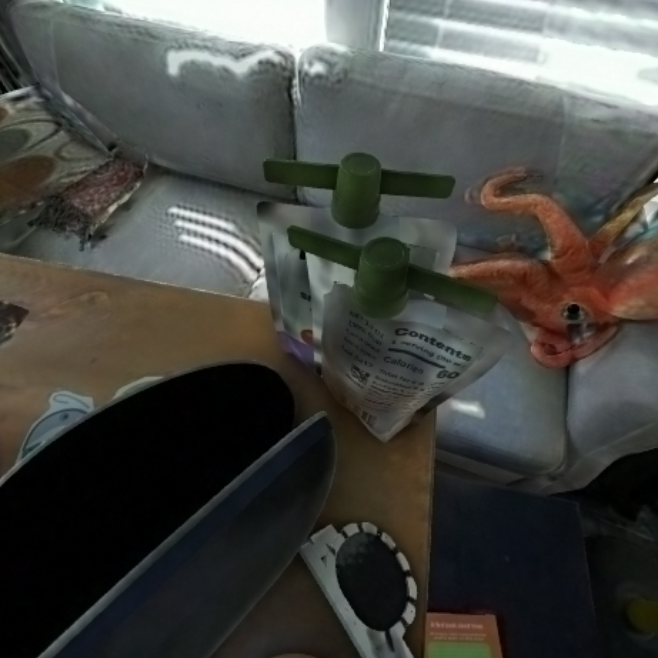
| the patterned cushion near (x=0, y=166) distance from viewpoint | 0.936 m. |
| true distance the patterned cushion near (x=0, y=166) to the red scarf near (x=93, y=194) | 0.203 m. |
| the red scarf near (x=93, y=194) z-depth | 1.039 m. |
| further back: the spot at (x=560, y=266) or the spot at (x=150, y=340) | The spot at (x=560, y=266). |
| the spot at (x=256, y=480) distance from viewpoint | 0.116 m. |
| the spot at (x=47, y=550) depth | 0.165 m. |
| further back: the spot at (x=617, y=329) or the spot at (x=448, y=227) | The spot at (x=617, y=329). |
| the spot at (x=373, y=370) depth | 0.147 m. |
